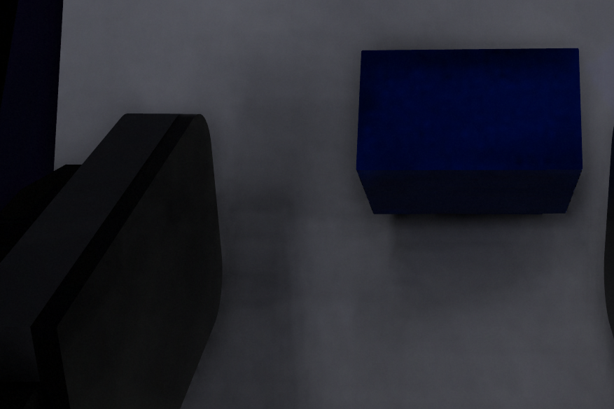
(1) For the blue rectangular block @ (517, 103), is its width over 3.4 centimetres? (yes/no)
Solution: No.
